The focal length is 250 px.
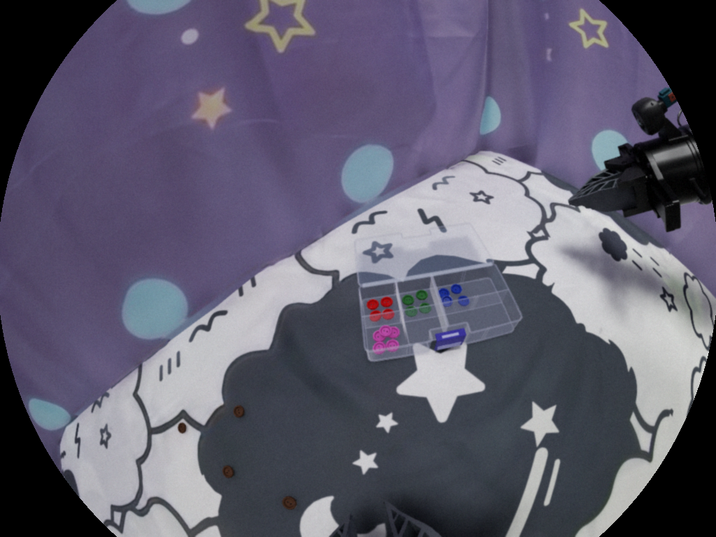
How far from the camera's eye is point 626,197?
4.74 inches

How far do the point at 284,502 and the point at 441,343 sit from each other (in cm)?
17.2

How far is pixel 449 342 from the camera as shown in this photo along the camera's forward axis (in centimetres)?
17.7

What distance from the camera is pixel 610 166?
0.453 ft

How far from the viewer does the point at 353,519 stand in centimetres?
8.1

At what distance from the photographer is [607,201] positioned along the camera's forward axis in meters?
0.141

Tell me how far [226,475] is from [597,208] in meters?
0.403

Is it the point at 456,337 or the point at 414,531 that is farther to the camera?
the point at 456,337

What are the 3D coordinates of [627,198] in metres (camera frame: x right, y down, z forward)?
(0.240, -0.063, 0.120)

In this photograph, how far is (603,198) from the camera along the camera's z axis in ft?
0.466

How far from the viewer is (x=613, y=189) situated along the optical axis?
12.9cm

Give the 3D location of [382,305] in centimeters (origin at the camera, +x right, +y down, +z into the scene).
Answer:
(2.2, 3.4, 22.2)

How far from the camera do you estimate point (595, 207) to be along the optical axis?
0.156 metres

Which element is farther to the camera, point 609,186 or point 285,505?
point 609,186

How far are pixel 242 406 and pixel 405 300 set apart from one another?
174 mm

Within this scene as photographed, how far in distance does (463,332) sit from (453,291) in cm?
5.4

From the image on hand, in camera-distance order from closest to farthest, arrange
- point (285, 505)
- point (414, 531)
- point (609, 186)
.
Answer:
point (414, 531)
point (285, 505)
point (609, 186)
